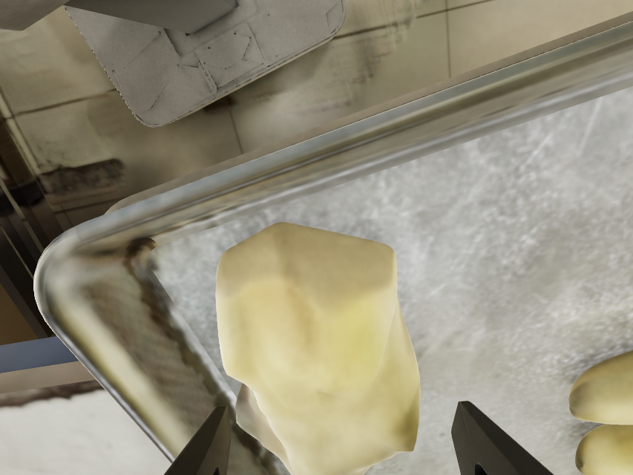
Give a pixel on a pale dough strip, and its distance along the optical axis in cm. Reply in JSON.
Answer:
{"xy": [610, 392], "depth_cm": 14.7}

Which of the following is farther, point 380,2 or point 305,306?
point 380,2

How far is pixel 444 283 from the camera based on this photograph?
0.15 m

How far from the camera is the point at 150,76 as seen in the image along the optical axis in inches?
29.87

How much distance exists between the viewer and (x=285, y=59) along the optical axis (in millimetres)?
750

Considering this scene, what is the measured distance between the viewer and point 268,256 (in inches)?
4.28

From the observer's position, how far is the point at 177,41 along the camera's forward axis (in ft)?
2.41

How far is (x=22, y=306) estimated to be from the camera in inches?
36.13

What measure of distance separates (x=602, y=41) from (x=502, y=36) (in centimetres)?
107.2

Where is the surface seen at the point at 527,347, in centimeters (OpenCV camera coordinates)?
(9.2, 4.8, 16.2)

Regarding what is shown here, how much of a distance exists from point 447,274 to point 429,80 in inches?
39.01

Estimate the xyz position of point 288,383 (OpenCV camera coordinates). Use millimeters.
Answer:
(-8, 41, 103)

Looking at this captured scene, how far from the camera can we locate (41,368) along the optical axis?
8.49 inches

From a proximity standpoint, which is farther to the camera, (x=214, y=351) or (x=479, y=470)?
(x=214, y=351)

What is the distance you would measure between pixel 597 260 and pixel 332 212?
0.10 metres

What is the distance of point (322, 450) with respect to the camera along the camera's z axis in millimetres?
121

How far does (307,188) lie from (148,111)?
2.620ft

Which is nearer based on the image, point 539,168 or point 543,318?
point 539,168
